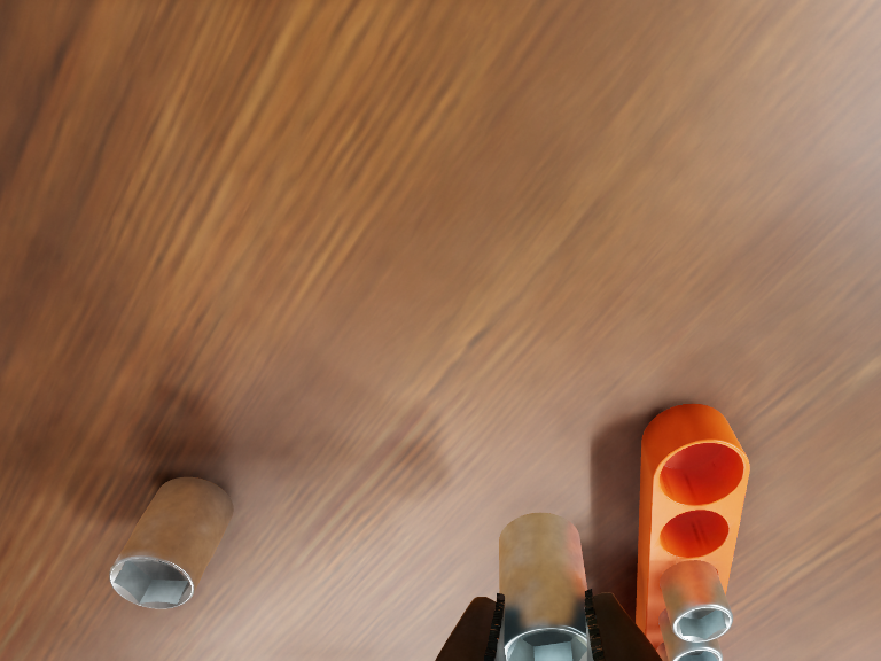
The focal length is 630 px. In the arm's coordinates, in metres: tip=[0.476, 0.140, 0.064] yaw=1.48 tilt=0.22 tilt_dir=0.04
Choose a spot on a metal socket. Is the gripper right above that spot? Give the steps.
Metal socket: pixel (179, 511)
Spot straight below the gripper: (530, 444)
Gap right in the image ≈ -0.069 m
Gap up in the image ≈ -0.002 m
Image right, in the arm's axes = (cos(yaw), sin(yaw)) = (cos(1.48), sin(1.48)) = (0.091, 0.996)
Image up, in the arm's axes = (-sin(yaw), cos(yaw)) = (-0.996, 0.091)
Move = gap right × image right + gap up × image up = -0.069 × (0.091, 0.996) + (-0.002) × (-0.996, 0.091) = (-0.004, -0.069) m
Target = tip + move = (0.476, 0.140) + (-0.004, -0.069) = (0.472, 0.071) m
Distance to move = √((-0.004)² + (-0.069)²) = 0.069 m
Lined up (within 0.02 m)? 0.069 ≥ 0.02, so no
